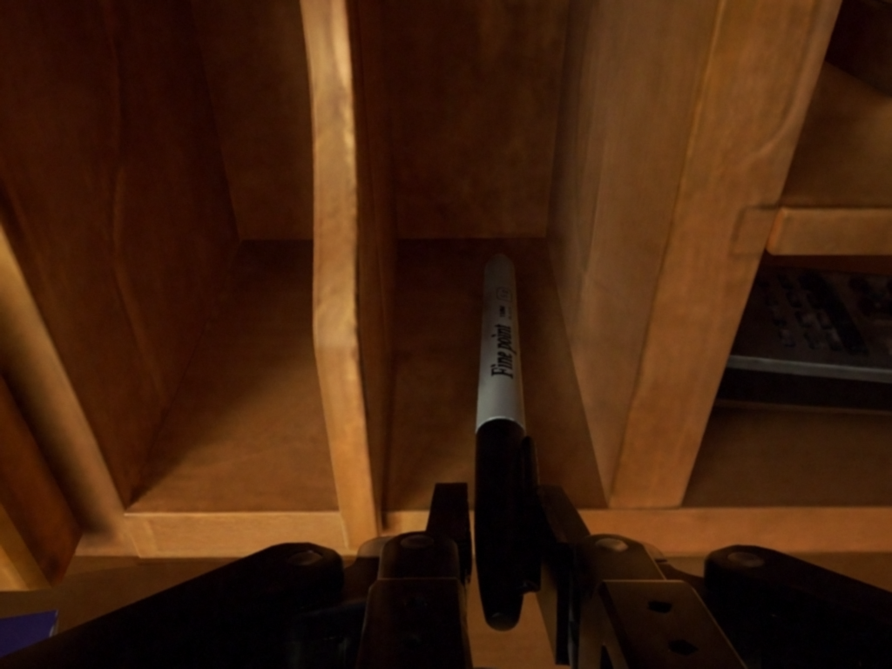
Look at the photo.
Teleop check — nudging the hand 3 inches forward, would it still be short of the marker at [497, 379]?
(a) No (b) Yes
(a)

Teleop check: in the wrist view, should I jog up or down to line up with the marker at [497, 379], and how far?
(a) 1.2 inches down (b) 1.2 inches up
(b)

